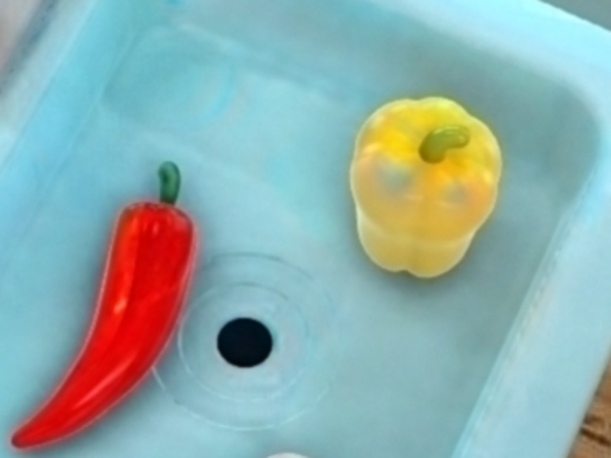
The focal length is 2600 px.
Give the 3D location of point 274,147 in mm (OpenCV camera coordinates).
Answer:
(-10, -27, 866)

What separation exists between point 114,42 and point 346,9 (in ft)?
0.26

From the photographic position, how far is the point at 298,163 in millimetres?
864

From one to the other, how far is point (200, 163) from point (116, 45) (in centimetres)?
4.8

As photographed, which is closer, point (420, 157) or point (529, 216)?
point (420, 157)

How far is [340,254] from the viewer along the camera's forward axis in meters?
0.85

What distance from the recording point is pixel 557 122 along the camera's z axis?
83.4cm

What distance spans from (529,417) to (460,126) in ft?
0.30

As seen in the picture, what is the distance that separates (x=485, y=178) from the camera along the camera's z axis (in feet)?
2.63

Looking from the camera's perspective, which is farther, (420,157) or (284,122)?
(284,122)

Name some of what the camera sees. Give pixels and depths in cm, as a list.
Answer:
- red pepper (149,295): 81.5 cm
- yellow bell pepper (424,158): 79.9 cm

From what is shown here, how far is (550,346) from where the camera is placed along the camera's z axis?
779mm

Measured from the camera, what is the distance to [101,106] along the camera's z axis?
0.87 meters

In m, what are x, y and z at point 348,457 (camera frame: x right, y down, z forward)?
(0.013, 0.072, 0.823)

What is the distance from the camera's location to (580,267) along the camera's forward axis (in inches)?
31.11

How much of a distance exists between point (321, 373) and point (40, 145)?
0.12 meters

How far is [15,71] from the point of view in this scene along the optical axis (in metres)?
0.81
